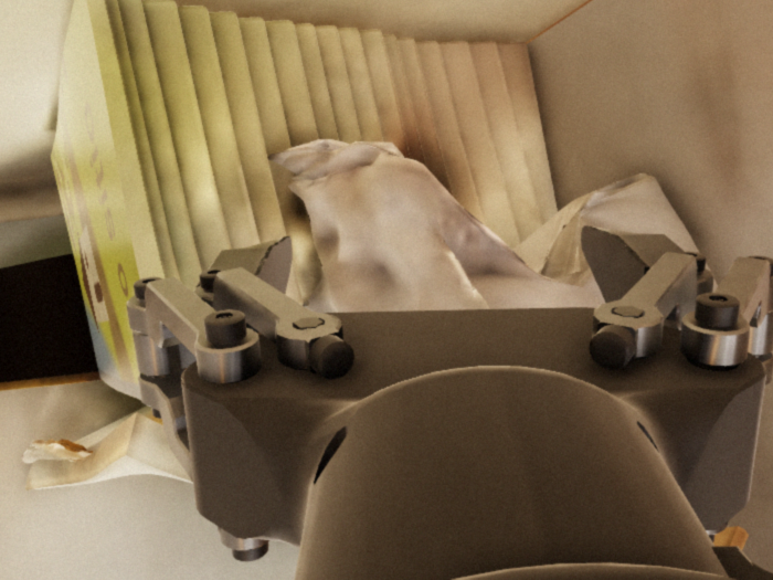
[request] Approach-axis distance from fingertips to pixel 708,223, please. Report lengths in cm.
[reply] 7 cm
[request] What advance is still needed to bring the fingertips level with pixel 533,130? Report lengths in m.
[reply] 0.16 m
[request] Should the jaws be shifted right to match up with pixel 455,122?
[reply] yes
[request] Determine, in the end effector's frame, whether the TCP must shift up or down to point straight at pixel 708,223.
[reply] down
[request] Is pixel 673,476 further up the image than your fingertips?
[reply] no
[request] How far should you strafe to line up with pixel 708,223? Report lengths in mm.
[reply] right: 113 mm
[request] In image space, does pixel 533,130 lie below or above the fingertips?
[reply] above
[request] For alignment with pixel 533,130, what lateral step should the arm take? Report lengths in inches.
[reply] right: 2 in
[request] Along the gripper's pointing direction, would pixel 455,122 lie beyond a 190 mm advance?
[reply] no
